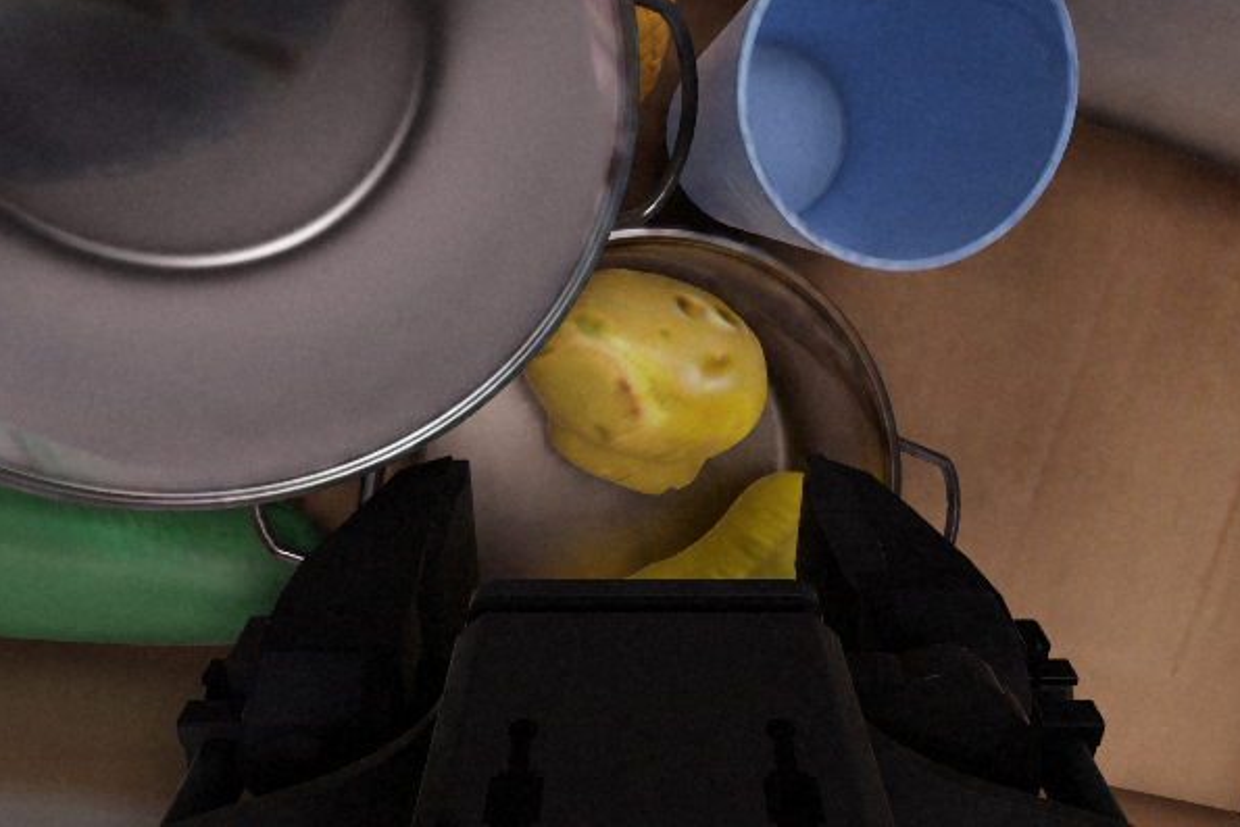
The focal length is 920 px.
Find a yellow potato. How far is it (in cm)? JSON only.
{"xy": [620, 417], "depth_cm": 15.4}
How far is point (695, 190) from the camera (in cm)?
17.0
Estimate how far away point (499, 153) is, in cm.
14.3
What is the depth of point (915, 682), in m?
0.084
